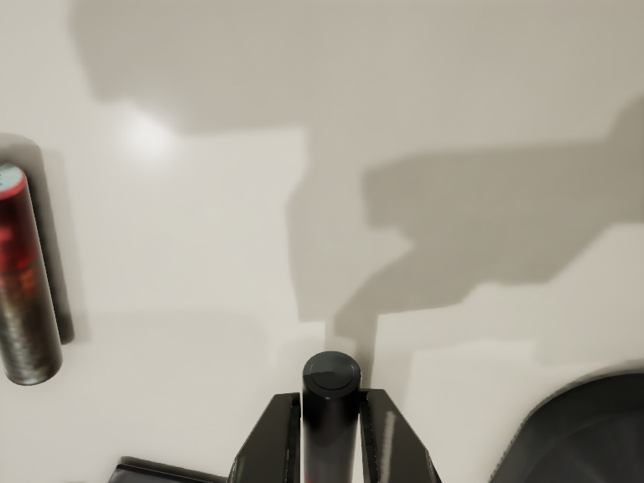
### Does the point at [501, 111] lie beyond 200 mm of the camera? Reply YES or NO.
NO

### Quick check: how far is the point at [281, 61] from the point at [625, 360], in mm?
Around 103 mm, point to point.

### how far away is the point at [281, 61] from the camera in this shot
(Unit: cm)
Roughly 8 cm.

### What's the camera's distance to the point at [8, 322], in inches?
Maybe 4 in.

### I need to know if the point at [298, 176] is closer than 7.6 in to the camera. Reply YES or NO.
YES

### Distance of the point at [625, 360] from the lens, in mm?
Estimated at 121 mm.

